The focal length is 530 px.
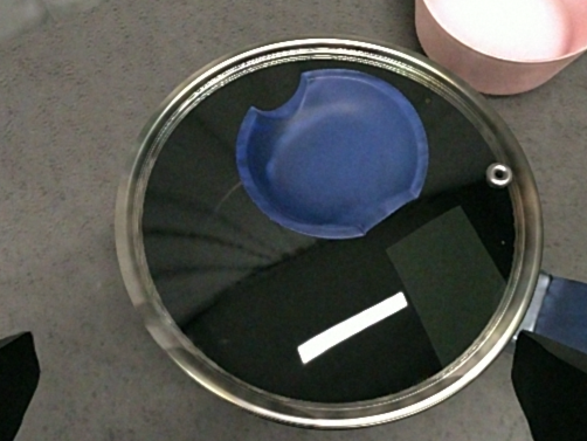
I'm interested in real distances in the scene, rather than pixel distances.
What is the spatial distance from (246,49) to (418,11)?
0.461 ft

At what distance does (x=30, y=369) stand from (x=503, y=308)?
0.551 feet

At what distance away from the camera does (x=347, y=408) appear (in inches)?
7.34

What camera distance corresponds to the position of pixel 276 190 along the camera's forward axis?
17.3cm

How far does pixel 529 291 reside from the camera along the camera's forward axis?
0.652ft

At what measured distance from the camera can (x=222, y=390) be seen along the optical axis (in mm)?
186

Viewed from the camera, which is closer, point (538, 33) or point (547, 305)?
point (547, 305)

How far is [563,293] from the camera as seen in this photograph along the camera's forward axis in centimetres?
21.2

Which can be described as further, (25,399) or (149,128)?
(149,128)

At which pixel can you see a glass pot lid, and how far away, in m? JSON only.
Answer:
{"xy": [298, 187], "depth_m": 0.176}

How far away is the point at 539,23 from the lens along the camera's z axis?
35.4 centimetres

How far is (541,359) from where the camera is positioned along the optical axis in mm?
82

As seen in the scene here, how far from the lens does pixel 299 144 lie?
7.18 inches

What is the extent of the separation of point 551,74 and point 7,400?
326mm

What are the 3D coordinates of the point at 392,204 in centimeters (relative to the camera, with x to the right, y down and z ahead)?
(3.2, -0.5, 17.0)

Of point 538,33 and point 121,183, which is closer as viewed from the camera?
point 121,183

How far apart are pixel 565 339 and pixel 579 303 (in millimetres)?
16

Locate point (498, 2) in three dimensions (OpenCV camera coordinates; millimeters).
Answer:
(136, -143, 361)
